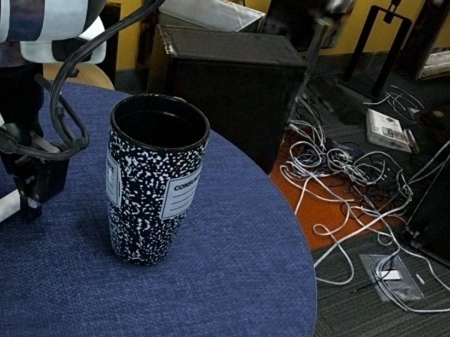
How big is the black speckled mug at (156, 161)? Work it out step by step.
Physical size: about 16.9 cm
Edges: (148, 265), (162, 94)
Apparent size = sqrt((162 - 148)^2 + (265 - 94)^2) = 172 px
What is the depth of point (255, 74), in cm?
160.9
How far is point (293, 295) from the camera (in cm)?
55.2
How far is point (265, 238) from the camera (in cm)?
60.8
